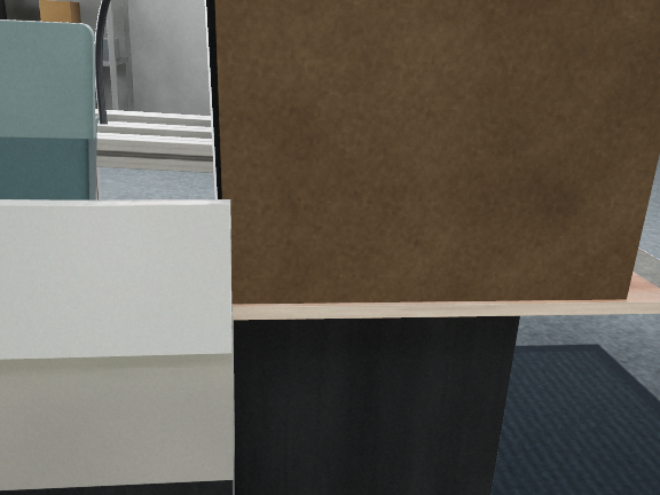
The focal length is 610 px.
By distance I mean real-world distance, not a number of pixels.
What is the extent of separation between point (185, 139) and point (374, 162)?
480 mm

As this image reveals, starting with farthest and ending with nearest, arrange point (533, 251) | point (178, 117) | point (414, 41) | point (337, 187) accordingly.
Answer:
point (178, 117) → point (533, 251) → point (337, 187) → point (414, 41)

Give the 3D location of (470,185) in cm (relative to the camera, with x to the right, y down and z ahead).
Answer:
(10.7, -4.8, 47.1)

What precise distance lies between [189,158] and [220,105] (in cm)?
43.5

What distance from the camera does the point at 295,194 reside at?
45.7cm

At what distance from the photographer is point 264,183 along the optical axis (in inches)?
17.76

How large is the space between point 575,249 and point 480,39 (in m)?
0.19

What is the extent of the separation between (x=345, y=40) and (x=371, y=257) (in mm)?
162

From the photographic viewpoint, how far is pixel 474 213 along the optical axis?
479mm

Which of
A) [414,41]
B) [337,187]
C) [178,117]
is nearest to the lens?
[414,41]

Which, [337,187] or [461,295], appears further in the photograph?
[461,295]

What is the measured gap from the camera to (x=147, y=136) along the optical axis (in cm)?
86.0

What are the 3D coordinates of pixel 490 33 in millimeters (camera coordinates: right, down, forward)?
(114, -151, 434)

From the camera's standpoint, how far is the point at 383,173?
0.46 m

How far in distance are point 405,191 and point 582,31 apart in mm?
170

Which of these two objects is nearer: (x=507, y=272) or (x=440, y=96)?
(x=440, y=96)

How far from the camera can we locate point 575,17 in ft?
1.44

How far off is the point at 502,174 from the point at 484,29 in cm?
10.8

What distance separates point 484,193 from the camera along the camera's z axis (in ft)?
1.56

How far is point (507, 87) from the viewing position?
1.472 ft

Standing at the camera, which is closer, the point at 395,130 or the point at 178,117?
the point at 395,130

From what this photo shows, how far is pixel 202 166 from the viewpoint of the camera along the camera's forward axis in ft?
2.79

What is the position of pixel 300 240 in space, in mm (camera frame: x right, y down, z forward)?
(-22, -6, 469)
